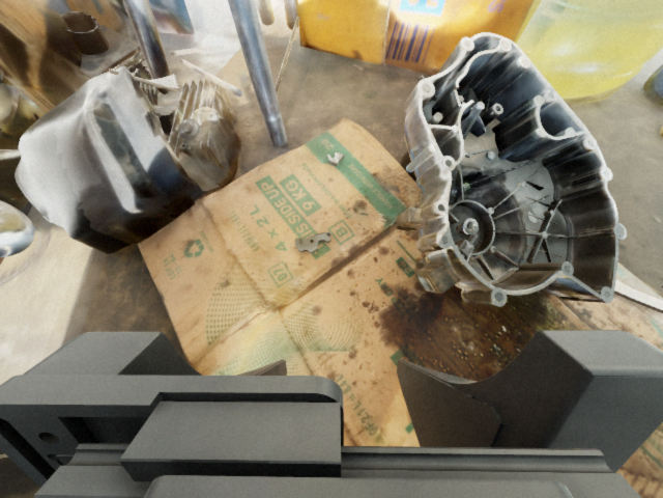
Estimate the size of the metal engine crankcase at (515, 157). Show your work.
True span ≈ 36.4 cm
Opposite edges: (507, 294), (522, 51)
Span in pixels = √((522 - 507)² + (294 - 51)²) = 243 px
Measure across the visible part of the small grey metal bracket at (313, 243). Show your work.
True span ≈ 6.0 cm
Opposite edges: (297, 247), (331, 239)
Span in pixels = √((331 - 297)² + (247 - 239)²) = 35 px
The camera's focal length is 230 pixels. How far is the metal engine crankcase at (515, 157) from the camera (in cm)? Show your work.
Depth = focal length × true span / span in pixels = 230 × 36.4 / 243 = 34.5 cm
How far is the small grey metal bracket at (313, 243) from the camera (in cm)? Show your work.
Depth = focal length × true span / span in pixels = 230 × 6.0 / 35 = 39.4 cm
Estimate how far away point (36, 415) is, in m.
0.036
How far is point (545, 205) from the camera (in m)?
0.390
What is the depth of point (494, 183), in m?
0.385
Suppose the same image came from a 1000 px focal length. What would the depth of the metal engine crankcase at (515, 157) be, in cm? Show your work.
Depth = focal length × true span / span in pixels = 1000 × 36.4 / 243 = 149.8 cm
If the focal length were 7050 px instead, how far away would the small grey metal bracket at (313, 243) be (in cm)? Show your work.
Depth = focal length × true span / span in pixels = 7050 × 6.0 / 35 = 1208.6 cm
